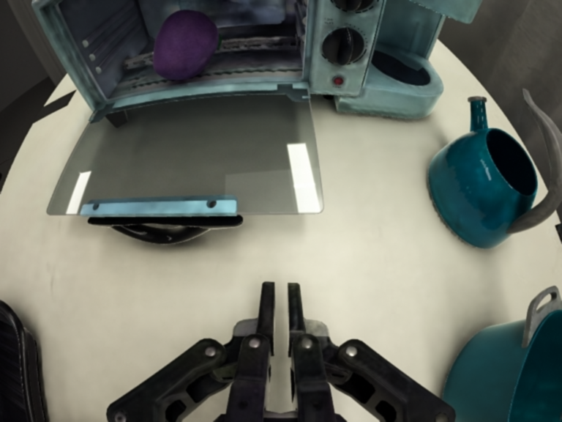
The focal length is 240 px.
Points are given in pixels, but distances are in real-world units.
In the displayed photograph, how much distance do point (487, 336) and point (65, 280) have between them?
0.386 m

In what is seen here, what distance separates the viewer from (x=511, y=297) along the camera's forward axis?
16.3cm

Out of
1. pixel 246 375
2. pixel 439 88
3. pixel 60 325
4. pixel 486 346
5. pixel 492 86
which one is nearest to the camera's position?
pixel 246 375

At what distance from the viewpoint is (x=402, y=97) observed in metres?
0.224

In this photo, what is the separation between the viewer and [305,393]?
0.066m

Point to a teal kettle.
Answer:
(473,204)

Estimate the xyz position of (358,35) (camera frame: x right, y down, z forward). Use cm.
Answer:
(6.6, -14.8, 16.3)

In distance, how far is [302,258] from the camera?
0.188 meters

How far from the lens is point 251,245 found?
0.193m

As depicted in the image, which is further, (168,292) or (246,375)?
(168,292)

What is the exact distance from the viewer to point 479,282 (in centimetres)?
17.3

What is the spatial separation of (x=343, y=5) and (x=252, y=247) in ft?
0.682

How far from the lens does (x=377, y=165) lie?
0.227 m

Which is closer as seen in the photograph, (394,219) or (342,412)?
(342,412)

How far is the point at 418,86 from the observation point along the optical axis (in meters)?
0.226

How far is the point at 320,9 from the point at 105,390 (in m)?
0.363

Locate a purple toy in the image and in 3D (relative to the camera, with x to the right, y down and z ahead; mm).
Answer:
(192, 39), at (-85, -163, 184)

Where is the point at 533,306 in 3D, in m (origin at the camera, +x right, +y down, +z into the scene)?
(0.161, 0.061, 0.087)

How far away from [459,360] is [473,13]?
12.30 inches
